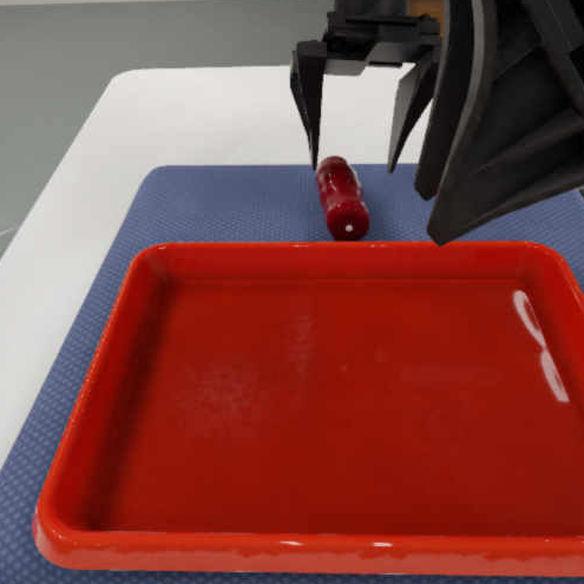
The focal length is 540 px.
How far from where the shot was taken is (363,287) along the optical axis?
43.6cm

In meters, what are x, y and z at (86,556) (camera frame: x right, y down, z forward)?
(-0.100, 0.129, 0.253)

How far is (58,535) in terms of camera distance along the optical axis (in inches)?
10.03

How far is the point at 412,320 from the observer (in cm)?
40.5

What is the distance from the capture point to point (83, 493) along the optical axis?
29.3 centimetres

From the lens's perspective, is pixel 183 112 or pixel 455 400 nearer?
pixel 455 400

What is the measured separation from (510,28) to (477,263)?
0.832 feet

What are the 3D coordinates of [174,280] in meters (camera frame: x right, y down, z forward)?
(-0.096, -0.007, 0.447)

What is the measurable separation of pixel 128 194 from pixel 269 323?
1.020 feet

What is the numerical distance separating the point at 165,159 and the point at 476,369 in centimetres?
48.0

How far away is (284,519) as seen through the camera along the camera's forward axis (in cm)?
28.5

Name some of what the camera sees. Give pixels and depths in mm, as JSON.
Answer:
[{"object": "red pepper", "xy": [342, 194], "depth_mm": 475}, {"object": "red tray", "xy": [363, 467], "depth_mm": 309}]

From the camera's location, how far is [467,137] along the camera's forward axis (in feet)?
0.734

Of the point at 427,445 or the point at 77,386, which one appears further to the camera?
the point at 77,386

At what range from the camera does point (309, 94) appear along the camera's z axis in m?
0.441

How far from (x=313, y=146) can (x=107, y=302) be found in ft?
0.703

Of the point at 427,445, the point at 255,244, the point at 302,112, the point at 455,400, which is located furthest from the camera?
the point at 302,112

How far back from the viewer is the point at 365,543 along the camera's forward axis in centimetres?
24.6
